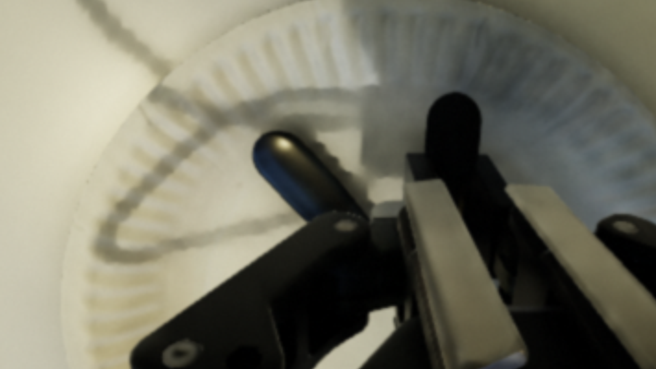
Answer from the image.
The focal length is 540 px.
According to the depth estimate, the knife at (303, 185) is 18.4 cm from the camera.
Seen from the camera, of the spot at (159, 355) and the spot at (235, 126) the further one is the spot at (235, 126).
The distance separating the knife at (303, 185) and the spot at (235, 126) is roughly 3.0 cm.
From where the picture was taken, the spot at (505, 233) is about 12.9 cm away.
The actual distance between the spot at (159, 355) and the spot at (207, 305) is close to 1.3 cm.
